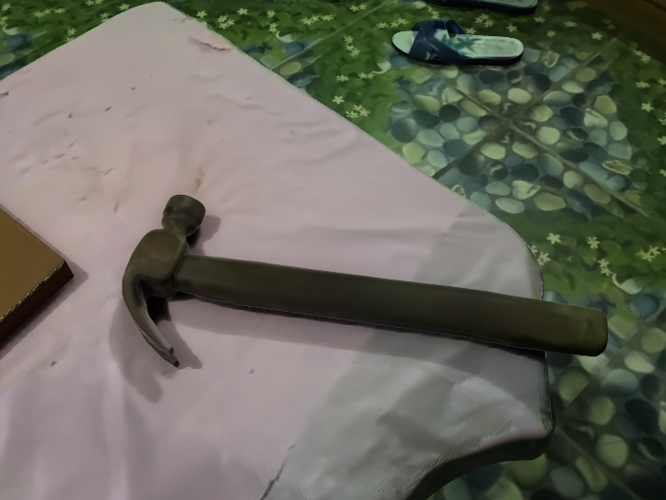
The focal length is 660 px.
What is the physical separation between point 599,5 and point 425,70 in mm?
446

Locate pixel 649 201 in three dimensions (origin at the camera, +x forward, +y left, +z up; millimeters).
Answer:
(1100, -527, 80)

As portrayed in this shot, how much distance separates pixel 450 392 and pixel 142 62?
1.307 feet

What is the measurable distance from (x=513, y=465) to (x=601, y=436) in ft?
0.42

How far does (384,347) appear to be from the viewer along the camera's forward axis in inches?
16.87

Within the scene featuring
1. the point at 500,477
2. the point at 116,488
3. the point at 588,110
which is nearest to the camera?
the point at 116,488

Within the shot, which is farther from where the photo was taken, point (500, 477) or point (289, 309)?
point (500, 477)

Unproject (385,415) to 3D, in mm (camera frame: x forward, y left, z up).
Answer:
(403, -32, -102)

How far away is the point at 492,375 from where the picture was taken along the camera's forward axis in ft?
1.39

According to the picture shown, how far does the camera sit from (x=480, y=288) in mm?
455

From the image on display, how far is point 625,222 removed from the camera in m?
1.07

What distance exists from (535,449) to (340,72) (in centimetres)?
97.9

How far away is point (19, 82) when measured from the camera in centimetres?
57.7

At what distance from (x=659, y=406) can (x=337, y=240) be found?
0.64 m

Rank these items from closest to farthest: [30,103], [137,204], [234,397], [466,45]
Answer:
[234,397], [137,204], [30,103], [466,45]

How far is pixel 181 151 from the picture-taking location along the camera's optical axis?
52.9cm

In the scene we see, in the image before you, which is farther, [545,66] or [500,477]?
[545,66]

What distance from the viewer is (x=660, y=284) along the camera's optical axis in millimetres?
1006

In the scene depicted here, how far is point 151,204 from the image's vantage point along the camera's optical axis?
0.50 meters

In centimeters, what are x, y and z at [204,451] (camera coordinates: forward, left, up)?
(38.9, 7.6, -11.9)

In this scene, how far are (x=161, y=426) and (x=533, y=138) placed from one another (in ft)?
3.16

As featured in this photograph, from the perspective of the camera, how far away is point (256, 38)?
4.422 ft

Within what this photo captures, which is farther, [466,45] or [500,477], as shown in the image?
[466,45]
